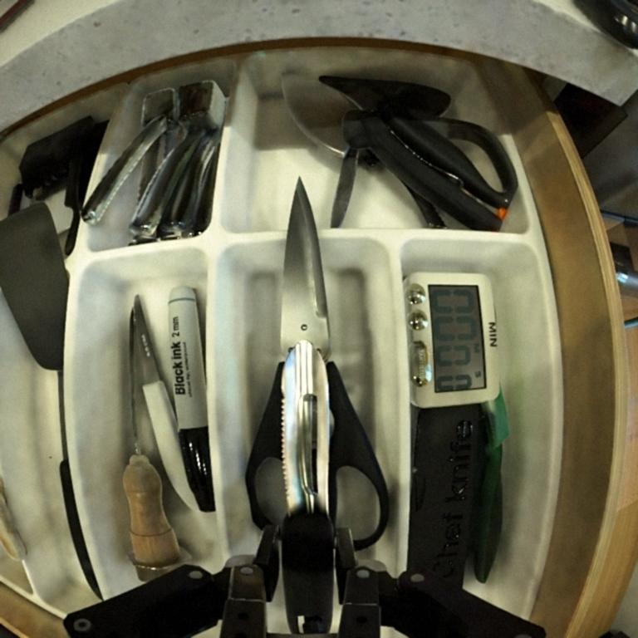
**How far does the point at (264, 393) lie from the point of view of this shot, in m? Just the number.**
0.188

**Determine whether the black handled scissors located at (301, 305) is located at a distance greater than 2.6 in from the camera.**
Yes

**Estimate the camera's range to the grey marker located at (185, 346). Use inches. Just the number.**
6.9

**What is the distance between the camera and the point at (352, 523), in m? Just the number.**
0.174

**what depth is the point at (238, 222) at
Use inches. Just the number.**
7.3

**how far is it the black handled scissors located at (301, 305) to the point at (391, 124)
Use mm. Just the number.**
128

